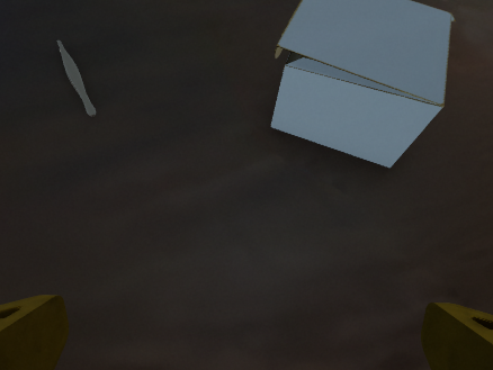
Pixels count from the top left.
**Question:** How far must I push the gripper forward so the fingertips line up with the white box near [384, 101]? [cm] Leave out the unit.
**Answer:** 12

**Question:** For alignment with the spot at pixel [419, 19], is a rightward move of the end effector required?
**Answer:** Yes

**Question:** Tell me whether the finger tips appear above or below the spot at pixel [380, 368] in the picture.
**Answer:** Above

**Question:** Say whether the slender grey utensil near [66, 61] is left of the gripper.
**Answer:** Yes

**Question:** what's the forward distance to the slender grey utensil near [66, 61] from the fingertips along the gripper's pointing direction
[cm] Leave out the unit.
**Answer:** 20

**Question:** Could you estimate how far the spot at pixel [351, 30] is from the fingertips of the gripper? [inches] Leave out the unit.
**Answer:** 7

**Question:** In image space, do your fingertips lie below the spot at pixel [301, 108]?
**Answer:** Yes

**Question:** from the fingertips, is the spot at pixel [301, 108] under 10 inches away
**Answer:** Yes

